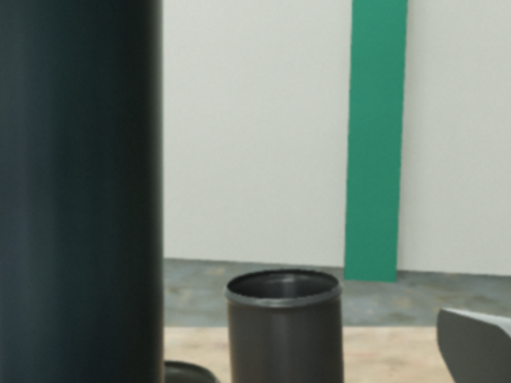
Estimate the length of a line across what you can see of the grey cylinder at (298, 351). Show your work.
True size ~ 8.3 cm
Opposite edges: (229, 353), (343, 351)
Size in the image = sqrt((343 - 229)**2 + (353 - 351)**2) = 114 px
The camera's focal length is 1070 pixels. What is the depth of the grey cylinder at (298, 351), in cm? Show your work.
Distance from the camera = focal length * true size / size in the image = 1070 * 8.3 / 114 = 77.9 cm
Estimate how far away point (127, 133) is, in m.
0.268
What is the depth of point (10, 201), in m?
0.255
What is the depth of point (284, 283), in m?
0.834
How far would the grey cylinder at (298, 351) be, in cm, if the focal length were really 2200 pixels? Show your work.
Distance from the camera = focal length * true size / size in the image = 2200 * 8.3 / 114 = 160.2 cm
